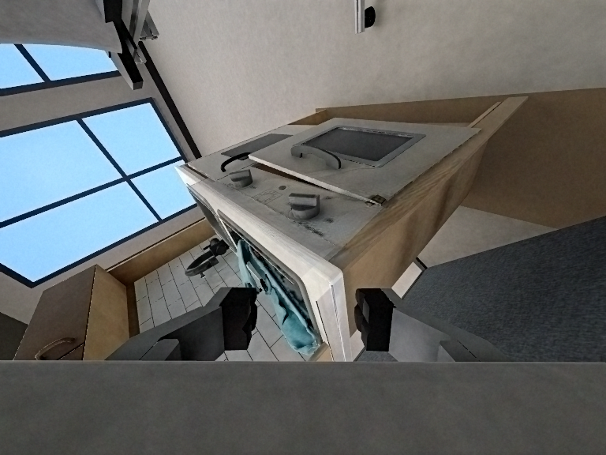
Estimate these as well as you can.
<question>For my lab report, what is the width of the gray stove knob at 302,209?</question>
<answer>The gray stove knob at 302,209: about 39mm.</answer>
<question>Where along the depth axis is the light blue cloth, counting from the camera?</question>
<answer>Around 324mm.</answer>
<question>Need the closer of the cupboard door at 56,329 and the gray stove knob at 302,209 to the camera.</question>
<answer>Should be the gray stove knob.</answer>
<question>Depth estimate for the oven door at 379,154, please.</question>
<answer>348mm, roughly.</answer>
